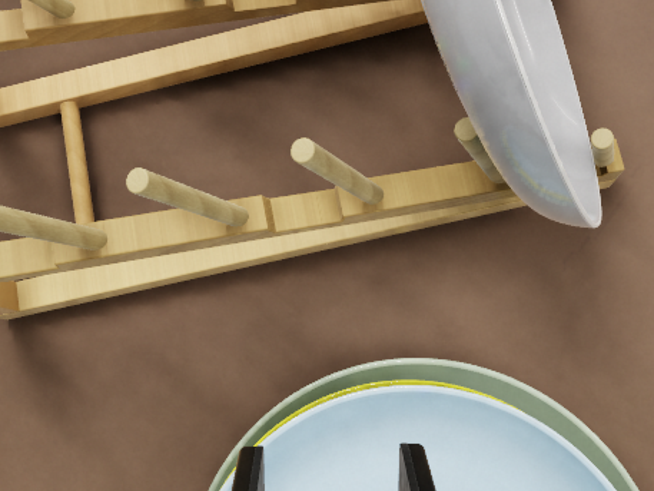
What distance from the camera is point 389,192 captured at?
1.068 ft

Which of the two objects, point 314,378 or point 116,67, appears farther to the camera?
point 116,67

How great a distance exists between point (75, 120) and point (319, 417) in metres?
0.20

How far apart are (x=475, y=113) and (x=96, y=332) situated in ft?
0.77

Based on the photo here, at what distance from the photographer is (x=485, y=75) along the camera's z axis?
21.3 cm

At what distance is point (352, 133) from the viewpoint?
0.39m

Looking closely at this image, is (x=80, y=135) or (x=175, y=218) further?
(x=80, y=135)

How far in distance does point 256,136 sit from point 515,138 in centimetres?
19.4

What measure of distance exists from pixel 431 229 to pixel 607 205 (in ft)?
0.27

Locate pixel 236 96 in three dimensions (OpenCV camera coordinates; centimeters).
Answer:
(-4.6, -7.5, 39.8)

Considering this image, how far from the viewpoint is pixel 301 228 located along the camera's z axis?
326mm

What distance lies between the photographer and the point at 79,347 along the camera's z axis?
0.38m

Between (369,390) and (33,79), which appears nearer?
(369,390)

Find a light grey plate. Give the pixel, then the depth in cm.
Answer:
(508, 103), 21.5 cm

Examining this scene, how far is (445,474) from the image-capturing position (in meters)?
0.32

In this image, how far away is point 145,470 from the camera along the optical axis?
368 mm

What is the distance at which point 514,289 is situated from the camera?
36.3 cm

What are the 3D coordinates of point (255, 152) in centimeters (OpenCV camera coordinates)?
(-3.6, -4.6, 39.1)

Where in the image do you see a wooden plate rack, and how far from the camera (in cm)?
[196,235], 31.3 cm
